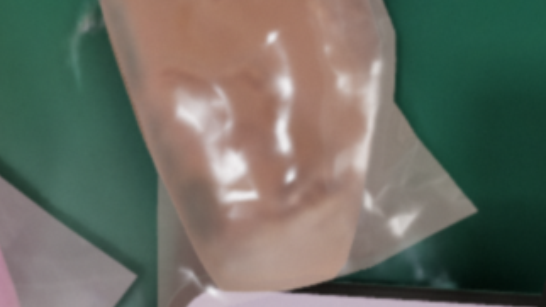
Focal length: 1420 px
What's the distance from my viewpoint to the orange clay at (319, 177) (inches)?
That's 10.0 in.
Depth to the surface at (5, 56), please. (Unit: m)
Approximately 0.277 m.
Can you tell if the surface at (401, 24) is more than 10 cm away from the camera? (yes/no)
Yes
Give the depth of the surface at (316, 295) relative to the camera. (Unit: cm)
26.9 cm.
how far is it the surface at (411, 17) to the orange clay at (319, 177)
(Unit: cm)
That's roughly 4.7 cm.
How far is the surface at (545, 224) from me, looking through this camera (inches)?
Somewhere near 11.2 in.
